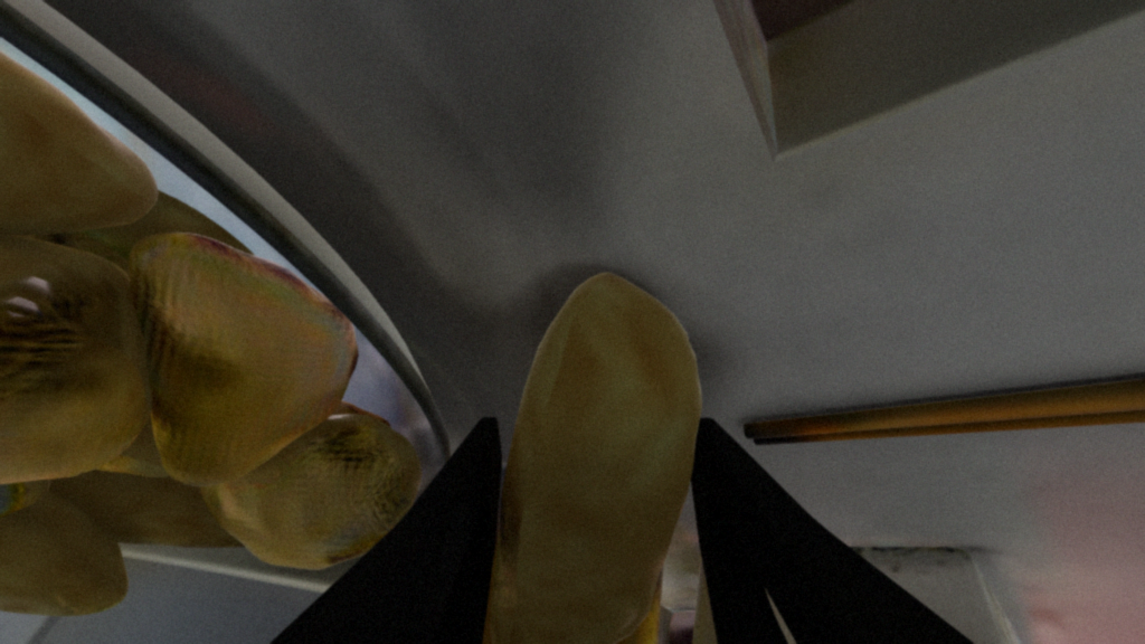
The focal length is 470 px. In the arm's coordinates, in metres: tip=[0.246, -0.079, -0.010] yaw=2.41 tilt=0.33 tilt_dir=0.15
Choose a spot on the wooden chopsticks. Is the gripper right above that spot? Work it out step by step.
Wooden chopsticks: pixel (808, 438)
Spot straight below the gripper: (613, 349)
Offset right in the image ≈ 0.052 m
Offset up in the image ≈ -0.016 m
Image right, in the arm's axes = (cos(yaw), sin(yaw)) = (cos(2.41), sin(2.41)) = (-0.744, 0.668)
Image up, in the arm's axes = (-sin(yaw), cos(yaw)) = (-0.668, -0.744)
Move = offset right · image right + offset up · image up = 0.052 · (-0.744, 0.668) + (-0.016) · (-0.668, -0.744) = (-0.028, 0.047) m
Target = tip + move = (0.246, -0.079) + (-0.028, 0.047) = (0.218, -0.032) m
Length of the move = √((-0.028)² + 0.047²) = 0.055 m
Lined up (within 0.02 m)? 0.055 ≥ 0.02, so no
